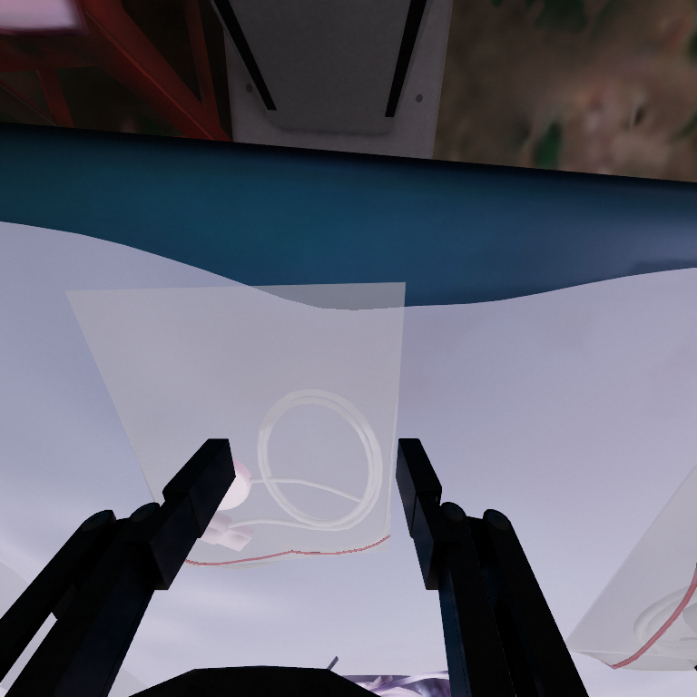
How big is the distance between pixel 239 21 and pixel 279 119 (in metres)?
0.16

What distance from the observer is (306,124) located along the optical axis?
16.13 inches

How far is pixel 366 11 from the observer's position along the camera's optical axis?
229 mm

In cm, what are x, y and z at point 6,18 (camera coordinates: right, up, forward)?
(-42.1, 40.7, 28.0)

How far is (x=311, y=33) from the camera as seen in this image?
0.829ft

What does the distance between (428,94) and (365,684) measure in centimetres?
76.3

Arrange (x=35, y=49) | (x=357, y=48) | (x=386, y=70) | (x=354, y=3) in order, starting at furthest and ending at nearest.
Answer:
1. (x=35, y=49)
2. (x=386, y=70)
3. (x=357, y=48)
4. (x=354, y=3)

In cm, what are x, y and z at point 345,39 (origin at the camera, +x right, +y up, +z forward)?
(-0.4, 35.0, 25.8)

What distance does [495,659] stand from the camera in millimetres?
35

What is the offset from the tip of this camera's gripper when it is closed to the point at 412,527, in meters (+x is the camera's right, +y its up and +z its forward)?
(0.031, -0.010, -0.016)

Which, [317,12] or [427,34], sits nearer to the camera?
[317,12]

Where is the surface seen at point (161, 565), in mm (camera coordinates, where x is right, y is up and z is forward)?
(-44, -51, 53)

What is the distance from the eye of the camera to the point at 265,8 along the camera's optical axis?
23.1cm

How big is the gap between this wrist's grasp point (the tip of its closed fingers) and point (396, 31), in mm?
424

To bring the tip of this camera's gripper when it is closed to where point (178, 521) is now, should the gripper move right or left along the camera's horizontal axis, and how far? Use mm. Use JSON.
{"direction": "left", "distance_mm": 31}

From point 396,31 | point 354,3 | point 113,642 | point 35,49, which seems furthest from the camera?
point 35,49

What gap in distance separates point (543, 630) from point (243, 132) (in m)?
0.64

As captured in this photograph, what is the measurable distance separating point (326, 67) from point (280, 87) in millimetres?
79

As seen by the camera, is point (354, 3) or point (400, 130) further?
point (400, 130)

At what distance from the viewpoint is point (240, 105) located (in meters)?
0.42

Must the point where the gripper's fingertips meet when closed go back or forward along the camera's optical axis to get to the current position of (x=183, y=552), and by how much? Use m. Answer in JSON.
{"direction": "back", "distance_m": 0.021}

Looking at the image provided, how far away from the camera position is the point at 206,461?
0.07 meters

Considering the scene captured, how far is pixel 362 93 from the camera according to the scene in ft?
1.09

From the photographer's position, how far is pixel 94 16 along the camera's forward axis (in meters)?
0.30

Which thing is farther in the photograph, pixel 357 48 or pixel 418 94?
pixel 418 94

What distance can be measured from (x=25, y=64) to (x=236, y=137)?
298 mm

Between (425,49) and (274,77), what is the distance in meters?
0.29
